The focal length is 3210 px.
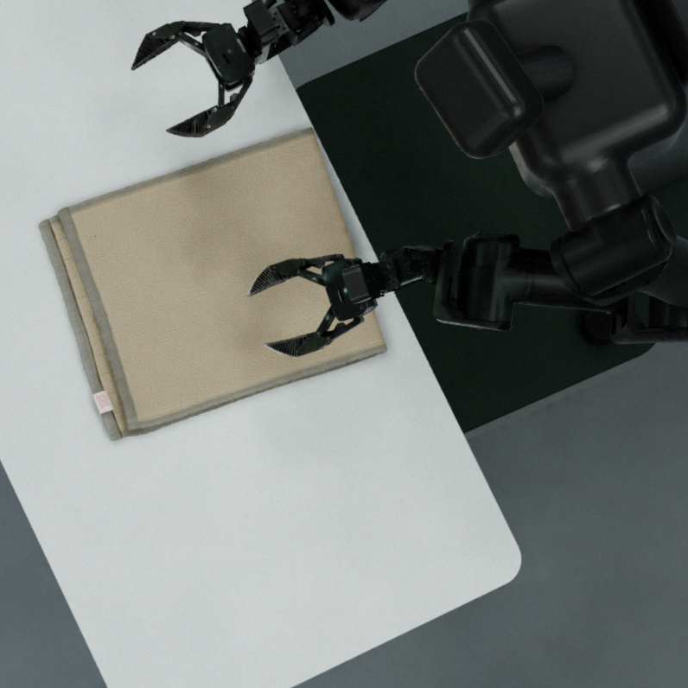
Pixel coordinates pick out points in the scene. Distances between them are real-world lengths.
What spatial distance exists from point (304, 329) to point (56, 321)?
34.8 centimetres

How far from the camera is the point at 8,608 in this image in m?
5.230

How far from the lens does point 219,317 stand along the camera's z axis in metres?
4.492

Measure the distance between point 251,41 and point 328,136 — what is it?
66.3 centimetres

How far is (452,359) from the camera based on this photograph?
498.1 centimetres

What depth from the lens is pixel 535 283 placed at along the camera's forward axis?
4.271 metres

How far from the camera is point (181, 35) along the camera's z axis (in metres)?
4.365

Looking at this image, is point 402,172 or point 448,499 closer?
point 448,499

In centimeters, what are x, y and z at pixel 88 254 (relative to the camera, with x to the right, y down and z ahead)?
(-35.9, -12.6, 450.0)

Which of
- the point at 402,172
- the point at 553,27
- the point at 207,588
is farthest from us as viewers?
the point at 402,172

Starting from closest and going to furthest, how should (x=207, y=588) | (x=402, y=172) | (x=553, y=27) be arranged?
1. (x=553, y=27)
2. (x=207, y=588)
3. (x=402, y=172)

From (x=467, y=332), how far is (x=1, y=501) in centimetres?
84.4

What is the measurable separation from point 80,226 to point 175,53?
284 mm

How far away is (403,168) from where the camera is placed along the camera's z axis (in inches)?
197.49

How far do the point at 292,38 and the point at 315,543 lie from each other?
0.701m

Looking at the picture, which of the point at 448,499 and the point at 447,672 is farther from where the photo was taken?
the point at 447,672

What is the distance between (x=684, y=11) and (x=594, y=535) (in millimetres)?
1545

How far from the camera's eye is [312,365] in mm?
4493

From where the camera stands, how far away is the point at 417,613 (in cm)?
446.1

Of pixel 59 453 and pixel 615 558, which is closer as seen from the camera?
pixel 59 453

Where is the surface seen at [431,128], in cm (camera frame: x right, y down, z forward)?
(13.7, -33.8, 502.7)

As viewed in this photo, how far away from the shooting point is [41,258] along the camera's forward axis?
4.503 m

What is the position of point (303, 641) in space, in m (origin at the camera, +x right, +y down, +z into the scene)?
(-0.056, 0.413, 4.449)
